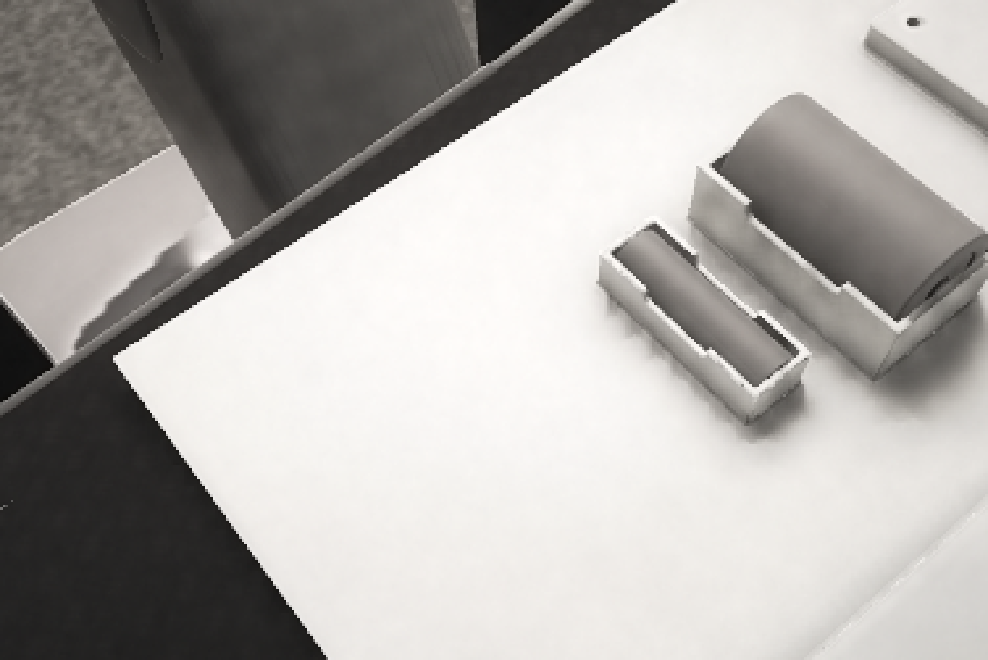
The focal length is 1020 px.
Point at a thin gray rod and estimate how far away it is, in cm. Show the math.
Pixel: (666, 274)
Edge pixels: (627, 244), (774, 375)
Size in pixels = √((774 - 627)² + (375 - 244)²) = 197 px
Real size ≈ 4.9 cm
Depth = focal length · real size / size in pixels = 1020 · 4.9 / 197 = 25.4 cm
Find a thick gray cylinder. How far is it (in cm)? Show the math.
Pixel: (897, 224)
Edge pixels: (746, 131), (945, 285)
Size in pixels = √((945 - 746)² + (285 - 131)²) = 252 px
Real size ≈ 5.9 cm
Depth = focal length · real size / size in pixels = 1020 · 5.9 / 252 = 23.9 cm
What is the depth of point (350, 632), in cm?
22.6
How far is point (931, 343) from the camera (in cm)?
25.2
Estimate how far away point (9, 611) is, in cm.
23.8
